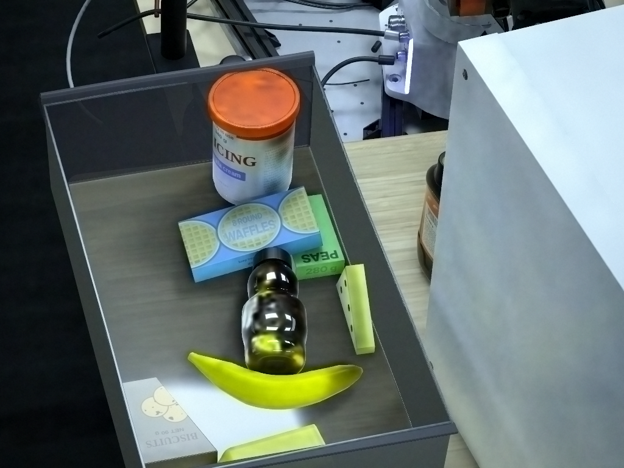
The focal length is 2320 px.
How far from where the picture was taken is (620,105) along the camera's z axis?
189.9cm

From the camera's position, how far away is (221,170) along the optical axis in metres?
2.354

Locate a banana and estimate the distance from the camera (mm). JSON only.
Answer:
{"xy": [333, 378], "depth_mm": 2184}

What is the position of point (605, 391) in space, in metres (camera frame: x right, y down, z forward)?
(0.232, 0.125, 1.832)

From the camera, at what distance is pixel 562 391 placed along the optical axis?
6.284 feet

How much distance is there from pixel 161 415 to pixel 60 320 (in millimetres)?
1539

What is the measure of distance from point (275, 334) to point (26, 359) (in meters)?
1.456

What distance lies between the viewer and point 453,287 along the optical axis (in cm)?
210.1

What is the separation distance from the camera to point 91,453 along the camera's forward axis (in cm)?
346.0

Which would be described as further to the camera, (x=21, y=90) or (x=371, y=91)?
(x=21, y=90)

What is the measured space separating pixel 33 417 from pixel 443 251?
1524mm

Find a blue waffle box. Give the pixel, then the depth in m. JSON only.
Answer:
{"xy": [212, 239], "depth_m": 2.307}

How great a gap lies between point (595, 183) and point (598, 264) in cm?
7.9

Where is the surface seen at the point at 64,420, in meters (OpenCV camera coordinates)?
(-0.374, 0.282, 3.501)

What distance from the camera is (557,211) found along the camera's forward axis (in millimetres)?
1833

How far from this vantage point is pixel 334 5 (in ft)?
9.684

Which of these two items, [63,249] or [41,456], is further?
[63,249]

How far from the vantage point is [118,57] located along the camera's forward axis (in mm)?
4085

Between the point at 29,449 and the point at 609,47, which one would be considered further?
the point at 29,449
